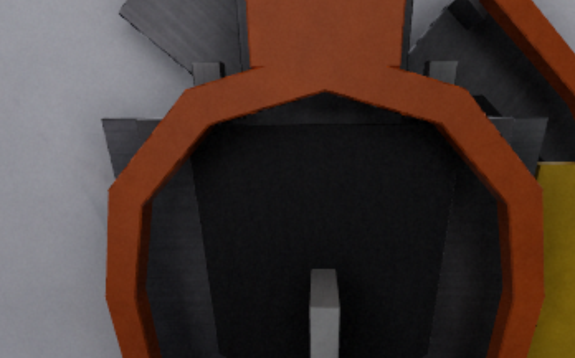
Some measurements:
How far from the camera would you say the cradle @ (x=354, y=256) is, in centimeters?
5.8 centimeters
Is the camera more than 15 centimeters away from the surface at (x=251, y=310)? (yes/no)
no
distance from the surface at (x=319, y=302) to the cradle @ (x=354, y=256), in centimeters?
1.4 centimeters
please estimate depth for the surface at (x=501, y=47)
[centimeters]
8.1 centimeters
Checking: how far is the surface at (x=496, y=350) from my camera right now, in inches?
2.1 inches
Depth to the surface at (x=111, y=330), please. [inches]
3.5 inches
